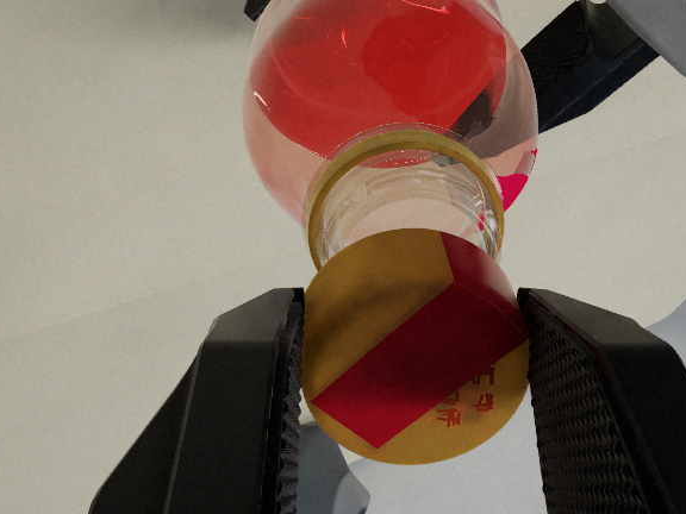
The distance between the lens and the yellow bottle cap at pixel (373, 336) is 10 cm.
The range from the camera to pixel (353, 357) is 10 cm.
The real-world distance between pixel (436, 254) and pixel (510, 489) is approximately 77 cm.
Relative to the camera, pixel (436, 254) sits at a depth of 10 cm.
The picture puts pixel (424, 286) at a depth of 10 cm.
The range from the camera to pixel (182, 249) is 35 cm.
The scene depth at pixel (369, 442) is 11 cm.
Seen from the camera, pixel (334, 401) lies at a depth of 10 cm.
